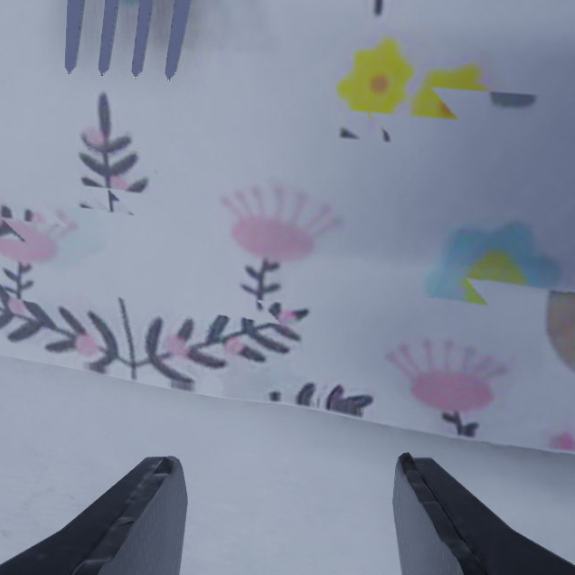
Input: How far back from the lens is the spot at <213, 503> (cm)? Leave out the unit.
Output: 23.8
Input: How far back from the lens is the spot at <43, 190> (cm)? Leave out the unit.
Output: 19.8
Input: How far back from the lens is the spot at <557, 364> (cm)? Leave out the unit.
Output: 18.5
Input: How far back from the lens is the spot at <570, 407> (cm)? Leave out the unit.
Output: 18.8
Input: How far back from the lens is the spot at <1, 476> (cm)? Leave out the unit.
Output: 25.2
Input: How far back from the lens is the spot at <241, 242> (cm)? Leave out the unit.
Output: 19.2
